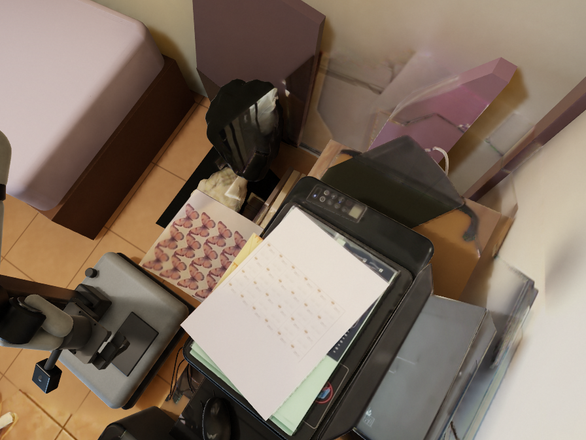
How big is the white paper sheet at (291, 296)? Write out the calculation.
True size ≈ 29.3 cm
Edges: (223, 372), (340, 244)
Size in pixels = √((340 − 223)² + (372 − 244)²) = 173 px
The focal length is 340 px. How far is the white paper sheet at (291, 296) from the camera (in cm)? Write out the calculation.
Depth = focal length × true size / size in pixels = 340 × 29.3 / 173 = 57.6 cm
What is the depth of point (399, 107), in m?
1.071
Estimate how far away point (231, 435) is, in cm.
62.3
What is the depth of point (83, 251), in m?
1.698
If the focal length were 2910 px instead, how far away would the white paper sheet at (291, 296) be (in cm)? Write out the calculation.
Depth = focal length × true size / size in pixels = 2910 × 29.3 / 173 = 492.8 cm
